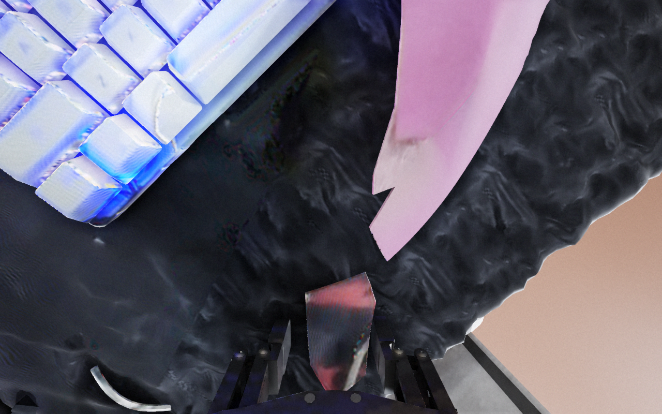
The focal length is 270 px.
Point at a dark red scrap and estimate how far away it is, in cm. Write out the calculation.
Position in the image: (336, 331)
Edges: (307, 334), (370, 330)
Span in pixels = sqrt((370 - 307)^2 + (334 - 330)^2) = 63 px
Physical span: about 3.2 cm
Depth = focal length * physical span / span in pixels = 270 * 3.2 / 63 = 13.7 cm
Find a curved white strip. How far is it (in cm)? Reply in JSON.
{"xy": [100, 376], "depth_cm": 13.6}
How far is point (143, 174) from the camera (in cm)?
11.9
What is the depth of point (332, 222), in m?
0.14
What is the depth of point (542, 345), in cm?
116.1
